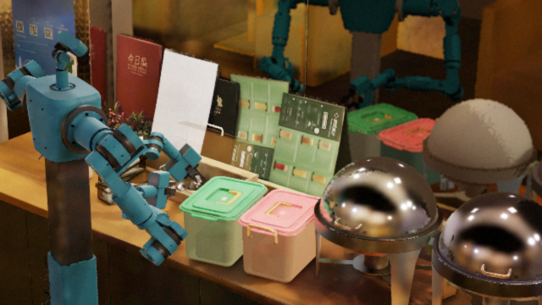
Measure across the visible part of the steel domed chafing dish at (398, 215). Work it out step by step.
True span ≈ 44.0 cm
Edges: (361, 271), (400, 161)
Span in the image = √((400 - 361)² + (271 - 161)²) = 117 px
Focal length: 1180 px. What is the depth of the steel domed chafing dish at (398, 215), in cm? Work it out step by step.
Distance = focal length · true span / span in the image = 1180 · 44.0 / 117 = 443.8 cm
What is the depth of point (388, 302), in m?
4.193
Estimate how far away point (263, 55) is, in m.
4.858
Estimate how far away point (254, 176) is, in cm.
486.0
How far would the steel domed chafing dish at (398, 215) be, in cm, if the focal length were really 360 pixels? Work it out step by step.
Distance = focal length · true span / span in the image = 360 · 44.0 / 117 = 135.4 cm
